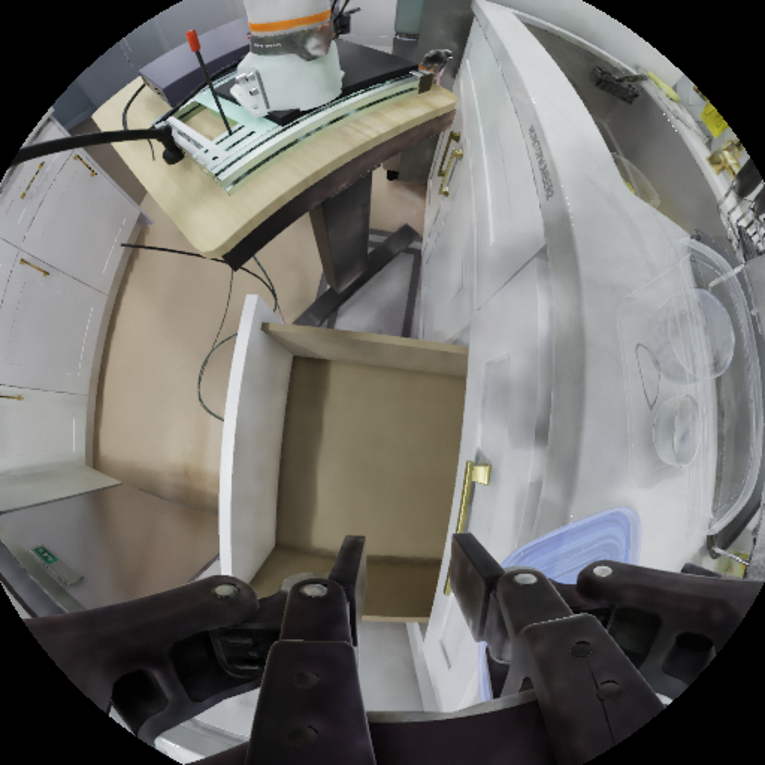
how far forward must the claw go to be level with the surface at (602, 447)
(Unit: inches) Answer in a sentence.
Looking down the gripper's axis, the fingertips are behind the surface at (602, 447) by 1.5 inches.
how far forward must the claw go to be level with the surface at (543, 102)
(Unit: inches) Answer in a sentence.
Looking down the gripper's axis, the fingertips are behind the surface at (543, 102) by 1.1 inches.
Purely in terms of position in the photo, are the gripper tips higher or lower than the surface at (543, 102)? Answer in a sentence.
In the photo, the gripper tips appear lower than the surface at (543, 102).
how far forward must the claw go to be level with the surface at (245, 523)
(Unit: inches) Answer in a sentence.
Looking down the gripper's axis, the fingertips are behind the surface at (245, 523) by 13.2 inches.
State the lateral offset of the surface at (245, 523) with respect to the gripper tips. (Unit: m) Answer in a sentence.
The left/right displacement of the surface at (245, 523) relative to the tool tip is 0.229 meters left.
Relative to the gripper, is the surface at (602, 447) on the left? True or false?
False
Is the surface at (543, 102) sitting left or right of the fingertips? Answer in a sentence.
Aligning the TCP with the surface at (543, 102) requires a shift to the right.
